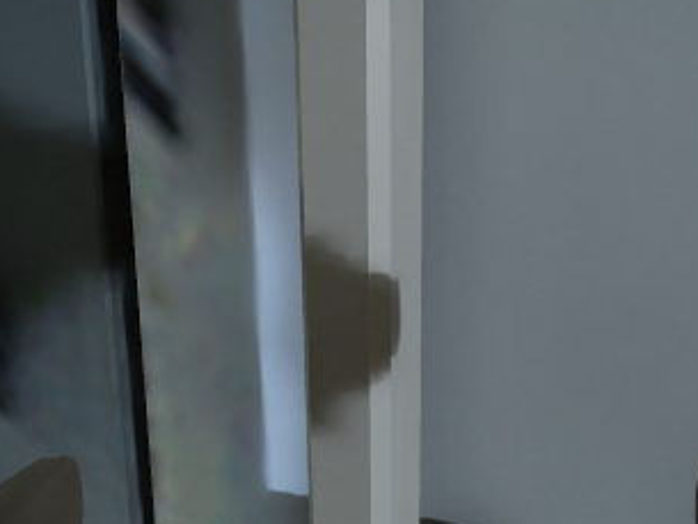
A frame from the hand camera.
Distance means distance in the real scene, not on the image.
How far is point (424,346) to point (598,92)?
4.0 cm
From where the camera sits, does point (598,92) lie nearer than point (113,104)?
yes
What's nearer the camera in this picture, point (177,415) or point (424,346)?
point (424,346)
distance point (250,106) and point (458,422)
4.7 cm
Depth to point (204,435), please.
18.7 cm
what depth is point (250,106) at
16.6 cm
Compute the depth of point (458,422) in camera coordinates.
16.4 cm
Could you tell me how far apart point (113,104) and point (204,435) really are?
4.8 cm
